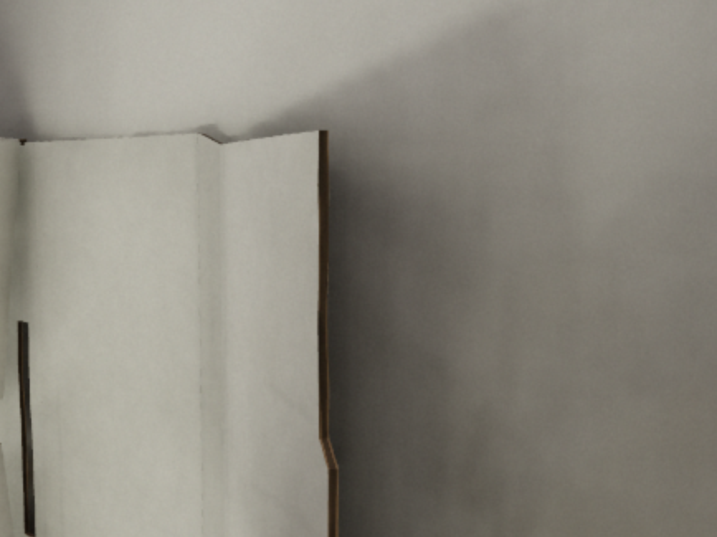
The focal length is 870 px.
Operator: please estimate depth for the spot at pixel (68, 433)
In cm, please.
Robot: About 13.7 cm
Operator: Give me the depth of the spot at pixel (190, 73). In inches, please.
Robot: About 4.6 in
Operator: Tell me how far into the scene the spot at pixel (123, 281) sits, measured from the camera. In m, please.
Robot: About 0.126 m
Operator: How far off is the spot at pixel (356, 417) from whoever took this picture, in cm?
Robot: About 10.4 cm
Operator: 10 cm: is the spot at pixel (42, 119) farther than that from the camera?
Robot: Yep
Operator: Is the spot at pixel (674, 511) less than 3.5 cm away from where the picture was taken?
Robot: Nope
